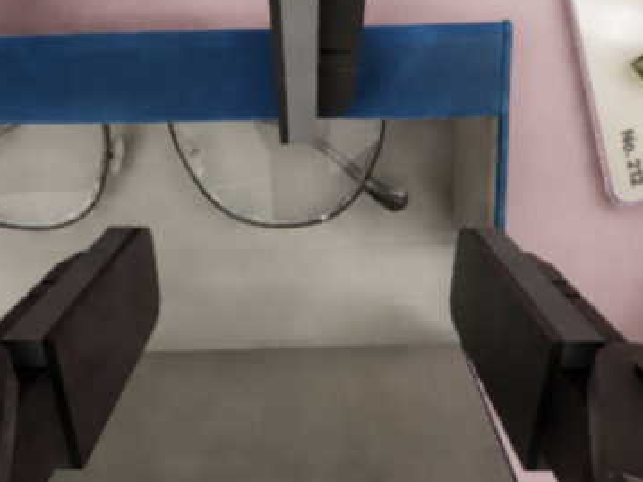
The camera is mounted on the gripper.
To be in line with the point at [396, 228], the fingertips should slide 3 centimeters to the right.
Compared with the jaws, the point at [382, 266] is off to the right.
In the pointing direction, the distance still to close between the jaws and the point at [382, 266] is 4 centimeters.
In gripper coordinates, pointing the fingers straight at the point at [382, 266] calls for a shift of 2 centimeters to the right and 2 centimeters down.
